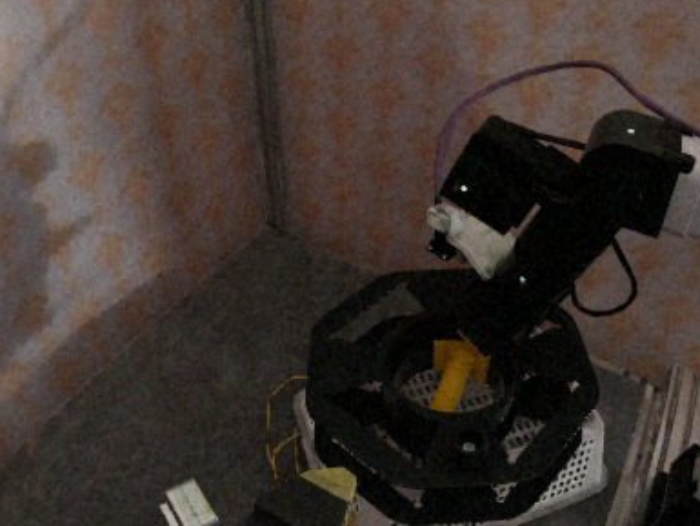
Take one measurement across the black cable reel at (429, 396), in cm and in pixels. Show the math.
Real size ≈ 25.6 cm
Opposite edges: (305, 402), (599, 390)
Size in pixels = √((599 − 305)² + (402 − 390)²) = 294 px
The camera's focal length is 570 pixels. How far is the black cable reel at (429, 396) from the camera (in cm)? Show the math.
Distance from the camera = focal length × real size ÷ size in pixels = 570 × 25.6 ÷ 294 = 49.6 cm
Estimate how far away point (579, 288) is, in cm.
80.9
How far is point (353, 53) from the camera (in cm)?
76.0
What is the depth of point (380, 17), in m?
0.695
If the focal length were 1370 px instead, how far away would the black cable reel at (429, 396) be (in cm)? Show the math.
Distance from the camera = focal length × real size ÷ size in pixels = 1370 × 25.6 ÷ 294 = 119.3 cm
